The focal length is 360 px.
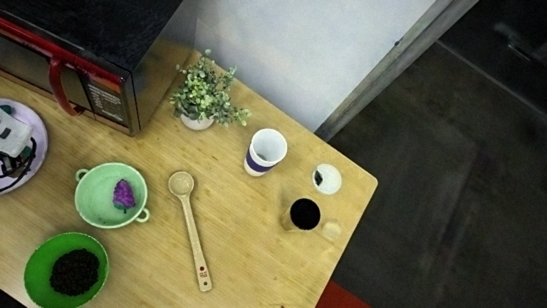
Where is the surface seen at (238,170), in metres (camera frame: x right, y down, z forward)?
(-0.097, 0.044, 0.979)

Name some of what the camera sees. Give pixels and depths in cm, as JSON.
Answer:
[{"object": "white cup", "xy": [258, 160], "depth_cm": 84.6}, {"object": "purple toy food", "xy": [121, 188], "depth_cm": 85.0}, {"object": "green plant", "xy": [196, 91], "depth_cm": 82.8}, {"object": "dark cup", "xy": [306, 214], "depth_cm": 91.6}, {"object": "bright green bowl", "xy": [52, 252], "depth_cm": 78.0}, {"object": "beige spoon", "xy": [181, 185], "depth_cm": 92.2}]

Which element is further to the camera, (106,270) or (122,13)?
(106,270)

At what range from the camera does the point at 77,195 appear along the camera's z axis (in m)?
0.807

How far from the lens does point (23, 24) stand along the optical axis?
658mm

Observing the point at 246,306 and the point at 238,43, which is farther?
the point at 238,43

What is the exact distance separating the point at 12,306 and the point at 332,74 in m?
1.534

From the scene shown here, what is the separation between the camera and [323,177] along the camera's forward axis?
40.67 inches

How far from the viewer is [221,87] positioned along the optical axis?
1.048 metres

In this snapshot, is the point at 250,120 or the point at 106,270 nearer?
the point at 106,270

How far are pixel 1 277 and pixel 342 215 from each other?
0.827 metres

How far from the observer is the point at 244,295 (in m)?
0.878

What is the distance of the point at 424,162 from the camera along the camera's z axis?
2.151m

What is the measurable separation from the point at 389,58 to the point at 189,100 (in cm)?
48.2

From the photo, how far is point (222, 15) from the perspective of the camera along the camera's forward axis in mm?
965

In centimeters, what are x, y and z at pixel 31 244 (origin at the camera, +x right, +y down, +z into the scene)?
(-54.6, 20.3, 80.2)

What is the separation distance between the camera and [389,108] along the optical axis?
2220 millimetres

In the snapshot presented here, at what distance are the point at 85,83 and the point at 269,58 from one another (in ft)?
1.580
